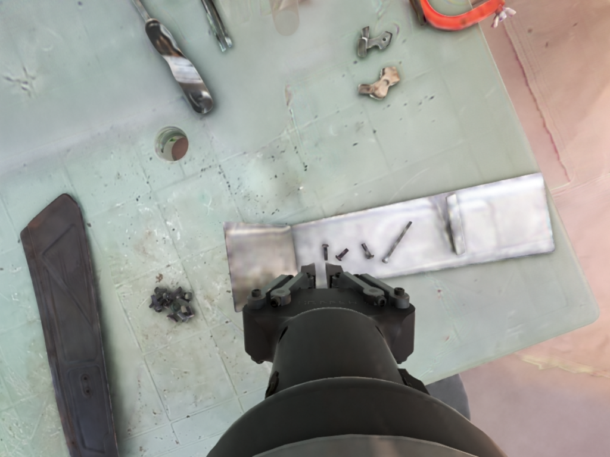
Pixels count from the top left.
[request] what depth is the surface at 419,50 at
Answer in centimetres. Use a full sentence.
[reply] From where the picture was taken, the surface at 419,50 is about 26.7cm away.
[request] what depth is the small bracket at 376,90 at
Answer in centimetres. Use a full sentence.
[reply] From where the picture was taken, the small bracket at 376,90 is about 26.7cm away.
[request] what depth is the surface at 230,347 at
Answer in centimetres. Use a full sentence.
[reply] From where the picture was taken, the surface at 230,347 is about 28.5cm away.
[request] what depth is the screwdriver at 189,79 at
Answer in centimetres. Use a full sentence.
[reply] From where the picture was taken, the screwdriver at 189,79 is about 25.8cm away.
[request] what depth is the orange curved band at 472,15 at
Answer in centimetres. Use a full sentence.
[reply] From where the picture was taken, the orange curved band at 472,15 is about 25.7cm away.
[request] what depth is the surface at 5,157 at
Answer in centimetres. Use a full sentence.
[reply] From where the picture was taken, the surface at 5,157 is about 29.1cm away.
